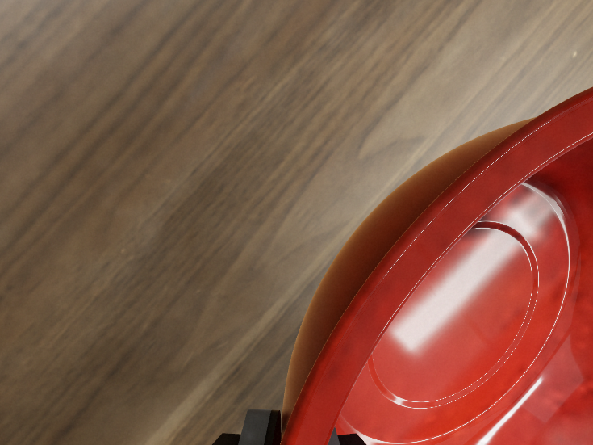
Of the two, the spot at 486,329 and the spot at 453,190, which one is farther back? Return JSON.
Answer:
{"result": "spot at 486,329"}
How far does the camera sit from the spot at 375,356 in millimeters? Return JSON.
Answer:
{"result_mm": 165}
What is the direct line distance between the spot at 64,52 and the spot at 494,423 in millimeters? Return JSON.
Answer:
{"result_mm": 197}
